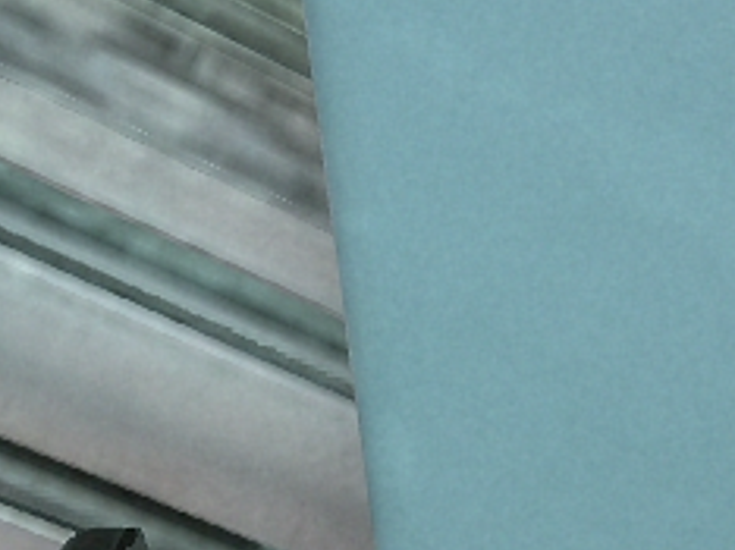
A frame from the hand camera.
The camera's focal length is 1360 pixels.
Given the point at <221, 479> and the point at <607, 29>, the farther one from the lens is the point at <221, 479>.
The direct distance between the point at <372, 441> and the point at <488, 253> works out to 1.6 cm.
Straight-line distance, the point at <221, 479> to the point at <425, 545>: 6.0 cm.
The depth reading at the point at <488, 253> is 8.4 cm.
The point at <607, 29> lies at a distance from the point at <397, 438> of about 3.0 cm.
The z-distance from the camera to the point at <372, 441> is 9.1 cm.
